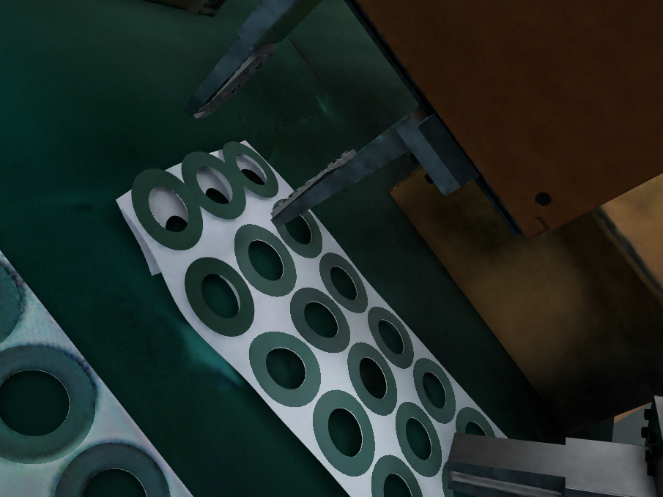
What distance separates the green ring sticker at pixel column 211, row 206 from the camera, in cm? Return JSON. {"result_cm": 22.6}
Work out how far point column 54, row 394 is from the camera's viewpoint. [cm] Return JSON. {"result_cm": 15.2}
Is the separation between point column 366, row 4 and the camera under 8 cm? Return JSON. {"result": false}
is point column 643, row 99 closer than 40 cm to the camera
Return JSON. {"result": true}
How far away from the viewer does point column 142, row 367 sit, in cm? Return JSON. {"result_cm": 17.5}
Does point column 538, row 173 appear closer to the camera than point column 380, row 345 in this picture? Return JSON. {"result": true}
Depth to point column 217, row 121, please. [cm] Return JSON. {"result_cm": 27.9}
